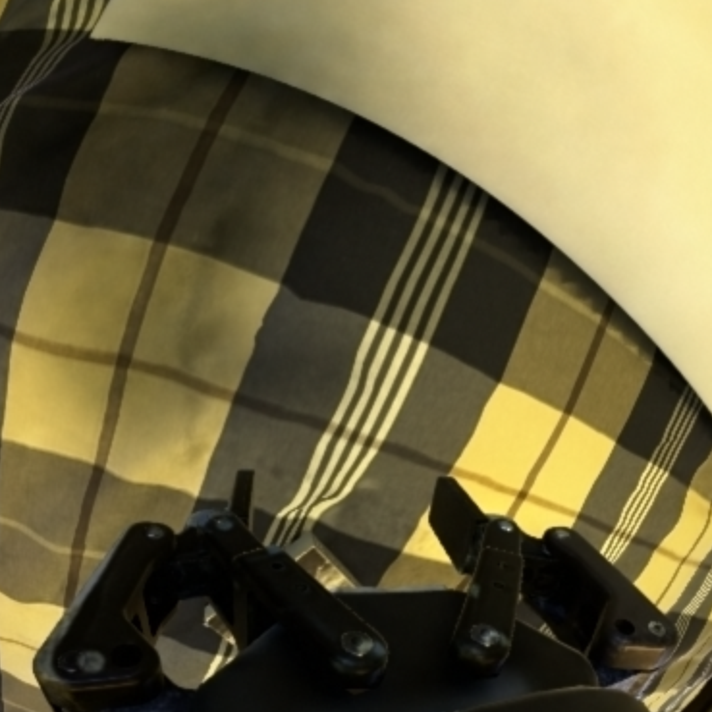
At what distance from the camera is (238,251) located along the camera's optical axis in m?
0.236

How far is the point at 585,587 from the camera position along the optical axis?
0.096 m

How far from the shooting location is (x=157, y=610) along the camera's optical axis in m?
0.090

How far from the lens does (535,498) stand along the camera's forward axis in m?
0.325

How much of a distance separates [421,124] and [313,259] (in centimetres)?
10.2

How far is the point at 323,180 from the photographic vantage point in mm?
242

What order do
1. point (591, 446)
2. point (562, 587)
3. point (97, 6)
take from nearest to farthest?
point (562, 587) → point (97, 6) → point (591, 446)

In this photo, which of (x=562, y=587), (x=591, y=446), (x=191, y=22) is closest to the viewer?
(x=562, y=587)

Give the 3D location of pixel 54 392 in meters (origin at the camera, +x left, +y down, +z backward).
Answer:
(0.187, 0.019, -0.220)

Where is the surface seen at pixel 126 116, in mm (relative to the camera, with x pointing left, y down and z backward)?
(127, -151, -204)

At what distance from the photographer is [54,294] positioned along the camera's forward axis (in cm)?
20.5

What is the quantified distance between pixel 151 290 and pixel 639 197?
0.284 metres

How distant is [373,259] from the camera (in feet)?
0.858

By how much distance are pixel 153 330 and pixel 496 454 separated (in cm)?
25.7

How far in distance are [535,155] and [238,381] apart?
8.41 inches

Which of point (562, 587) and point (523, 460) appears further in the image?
point (523, 460)

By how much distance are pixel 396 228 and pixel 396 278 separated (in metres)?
0.032

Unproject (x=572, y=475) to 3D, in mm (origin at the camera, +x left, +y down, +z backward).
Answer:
(-191, 94, -329)

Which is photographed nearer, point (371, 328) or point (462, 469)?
point (371, 328)

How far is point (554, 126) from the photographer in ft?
0.605

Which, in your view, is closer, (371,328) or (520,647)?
(520,647)

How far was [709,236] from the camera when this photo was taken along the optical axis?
0.203 m

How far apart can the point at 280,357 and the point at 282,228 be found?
7.8cm
